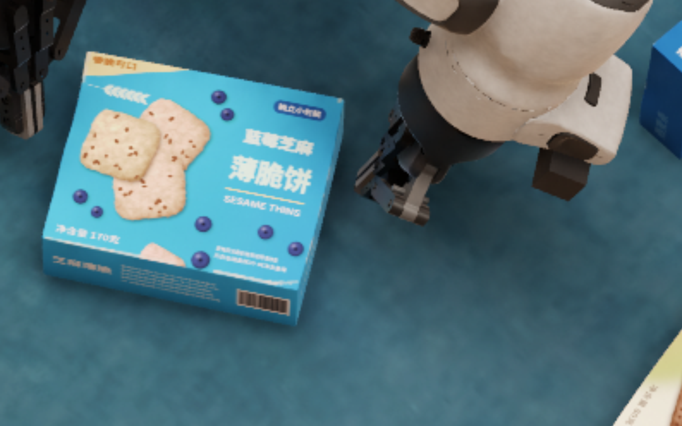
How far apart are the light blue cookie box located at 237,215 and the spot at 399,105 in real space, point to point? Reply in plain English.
~0.16 meters

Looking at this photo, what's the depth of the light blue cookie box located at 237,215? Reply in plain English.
I'd say 2.92 meters.

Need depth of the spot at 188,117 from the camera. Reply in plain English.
I'd estimate 2.96 meters.

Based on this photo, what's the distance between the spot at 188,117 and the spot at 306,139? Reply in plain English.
I get 0.08 meters.

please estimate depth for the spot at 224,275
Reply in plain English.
2.90 meters or so.

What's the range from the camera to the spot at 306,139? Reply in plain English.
Around 2.95 meters.

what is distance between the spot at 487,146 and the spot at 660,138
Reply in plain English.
About 0.24 meters.

